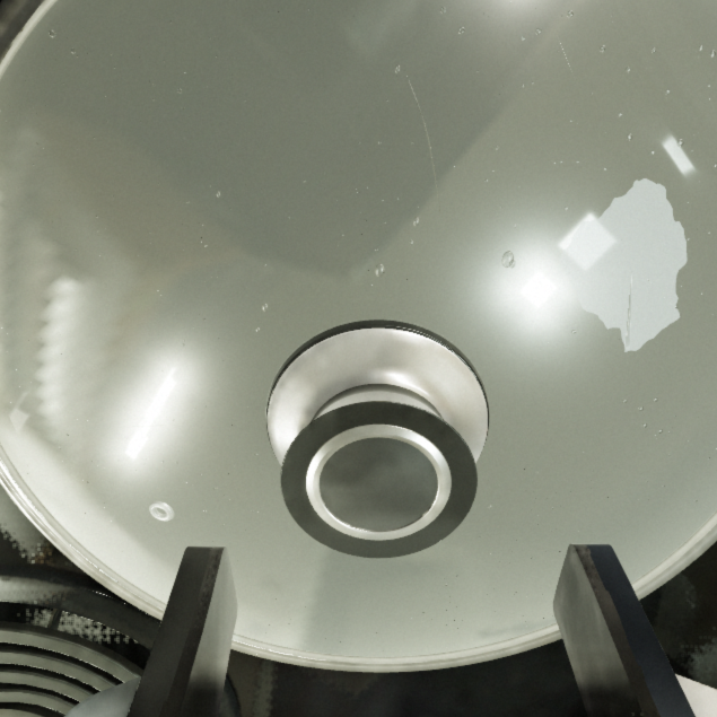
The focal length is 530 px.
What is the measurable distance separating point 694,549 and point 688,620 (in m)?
0.065

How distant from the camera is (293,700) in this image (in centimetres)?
24.3

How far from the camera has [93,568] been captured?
197mm

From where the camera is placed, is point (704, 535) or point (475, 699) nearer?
point (704, 535)

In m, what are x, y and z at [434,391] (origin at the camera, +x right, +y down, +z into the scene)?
(0.019, 0.008, 0.135)

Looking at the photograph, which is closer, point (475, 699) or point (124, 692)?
point (124, 692)

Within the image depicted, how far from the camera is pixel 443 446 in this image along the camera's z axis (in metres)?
0.119

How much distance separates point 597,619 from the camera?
90mm

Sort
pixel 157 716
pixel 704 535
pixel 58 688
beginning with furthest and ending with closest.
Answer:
pixel 58 688
pixel 704 535
pixel 157 716

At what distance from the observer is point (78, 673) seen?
214 mm

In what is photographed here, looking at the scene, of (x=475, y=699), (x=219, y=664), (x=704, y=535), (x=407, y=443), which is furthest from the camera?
(x=475, y=699)

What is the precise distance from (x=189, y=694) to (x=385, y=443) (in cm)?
5.9

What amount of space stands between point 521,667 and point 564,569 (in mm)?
167

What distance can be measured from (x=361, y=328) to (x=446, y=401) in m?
0.029

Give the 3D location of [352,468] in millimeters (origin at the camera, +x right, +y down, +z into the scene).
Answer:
(-1, 25, 122)

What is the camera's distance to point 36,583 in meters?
0.206

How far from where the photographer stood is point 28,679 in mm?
215

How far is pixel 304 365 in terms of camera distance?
0.136 meters

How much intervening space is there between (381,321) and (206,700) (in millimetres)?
86

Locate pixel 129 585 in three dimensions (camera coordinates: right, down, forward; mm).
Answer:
(-87, 86, 203)

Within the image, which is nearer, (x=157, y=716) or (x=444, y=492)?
(x=157, y=716)

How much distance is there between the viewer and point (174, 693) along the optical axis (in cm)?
7.8
